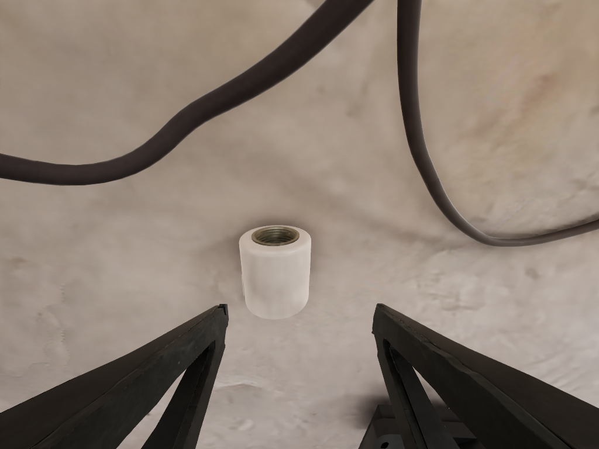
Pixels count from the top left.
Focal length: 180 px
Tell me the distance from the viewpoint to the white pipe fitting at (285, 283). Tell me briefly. Estimated at 96 mm.
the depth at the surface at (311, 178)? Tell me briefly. About 120 mm.
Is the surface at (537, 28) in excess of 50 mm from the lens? yes
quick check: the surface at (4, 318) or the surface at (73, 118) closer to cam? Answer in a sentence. The surface at (73, 118) is in front.
